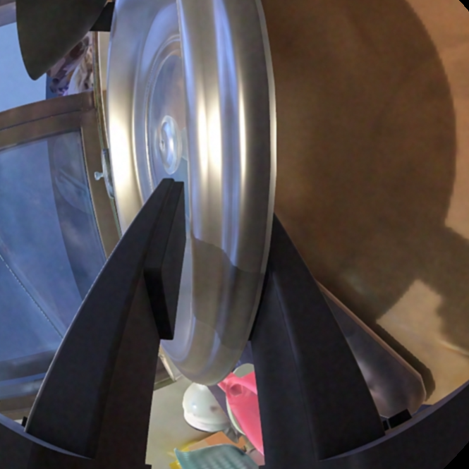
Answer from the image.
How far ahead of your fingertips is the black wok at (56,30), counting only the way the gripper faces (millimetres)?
177
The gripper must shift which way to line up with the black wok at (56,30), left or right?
left
